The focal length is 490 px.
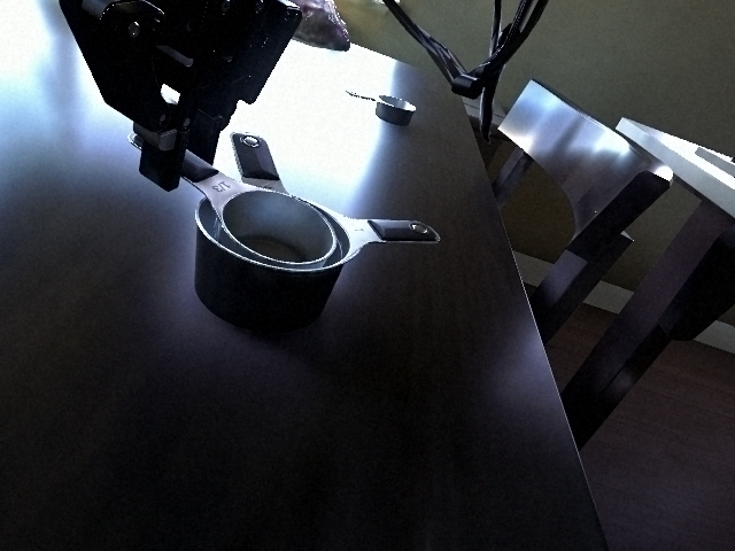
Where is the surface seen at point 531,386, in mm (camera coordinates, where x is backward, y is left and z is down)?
(-303, -101, 68)

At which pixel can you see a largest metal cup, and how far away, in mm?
[223, 286], 250 mm

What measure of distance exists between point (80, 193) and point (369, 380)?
226mm

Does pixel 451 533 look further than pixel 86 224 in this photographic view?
No

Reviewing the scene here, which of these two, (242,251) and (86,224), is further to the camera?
(86,224)

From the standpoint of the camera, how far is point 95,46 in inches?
7.32

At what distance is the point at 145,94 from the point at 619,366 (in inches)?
32.72

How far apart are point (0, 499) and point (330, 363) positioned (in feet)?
0.478

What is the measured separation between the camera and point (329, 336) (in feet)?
0.923

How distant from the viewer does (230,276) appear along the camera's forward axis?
0.244m

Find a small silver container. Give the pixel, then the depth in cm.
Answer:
(394, 115), 71.4 cm

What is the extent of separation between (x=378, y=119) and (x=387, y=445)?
57.9 cm

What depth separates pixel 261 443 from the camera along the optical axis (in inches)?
8.24

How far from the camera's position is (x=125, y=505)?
172 mm

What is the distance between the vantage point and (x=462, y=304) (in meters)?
0.358

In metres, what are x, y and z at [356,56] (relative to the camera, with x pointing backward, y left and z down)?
(-1.131, 0.025, -0.502)

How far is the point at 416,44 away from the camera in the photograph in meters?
1.793

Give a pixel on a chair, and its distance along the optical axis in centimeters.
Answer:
(571, 137), 62.8 centimeters

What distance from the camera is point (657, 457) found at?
4.930ft

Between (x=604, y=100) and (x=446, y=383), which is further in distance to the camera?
(x=604, y=100)
